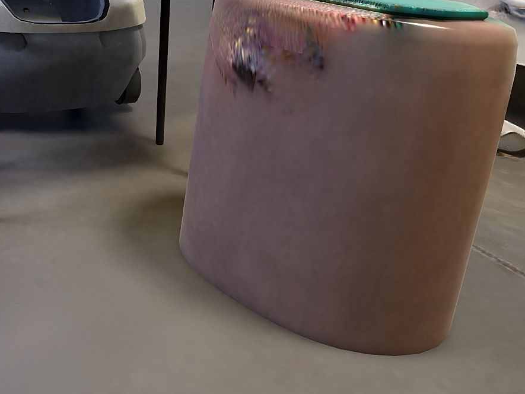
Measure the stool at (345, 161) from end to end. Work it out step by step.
Real size ~ 44.4 cm
Opposite edges: (320, 342), (367, 10)
Size in pixels = sqrt((367 - 320)**2 + (342 - 10)**2) = 335 px
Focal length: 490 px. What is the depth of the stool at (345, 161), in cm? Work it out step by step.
Depth = focal length * real size / size in pixels = 490 * 44.4 / 335 = 64.9 cm
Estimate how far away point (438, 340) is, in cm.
71.5
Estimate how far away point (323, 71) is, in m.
0.583
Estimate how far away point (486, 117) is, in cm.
57.7
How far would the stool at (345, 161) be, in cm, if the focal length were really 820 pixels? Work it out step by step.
Depth = focal length * real size / size in pixels = 820 * 44.4 / 335 = 108.7 cm
